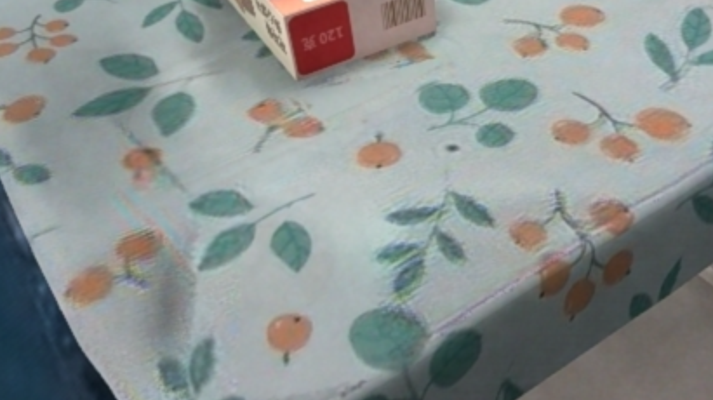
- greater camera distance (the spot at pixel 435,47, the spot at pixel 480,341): the spot at pixel 435,47
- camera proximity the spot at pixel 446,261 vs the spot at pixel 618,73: the spot at pixel 446,261
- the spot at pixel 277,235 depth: 0.439 m
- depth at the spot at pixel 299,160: 0.481 m
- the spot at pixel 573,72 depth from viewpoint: 0.511 m
